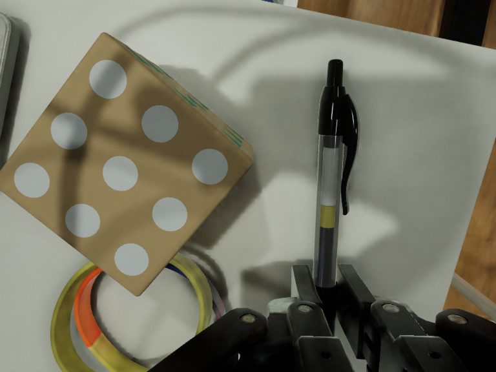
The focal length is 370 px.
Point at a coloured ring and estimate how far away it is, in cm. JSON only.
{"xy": [87, 326], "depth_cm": 17.0}
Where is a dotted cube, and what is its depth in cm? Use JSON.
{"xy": [161, 166], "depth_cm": 10.8}
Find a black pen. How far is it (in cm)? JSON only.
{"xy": [344, 114], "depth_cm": 13.8}
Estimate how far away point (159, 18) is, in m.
0.154
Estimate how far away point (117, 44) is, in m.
0.103
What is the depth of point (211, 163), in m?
0.108
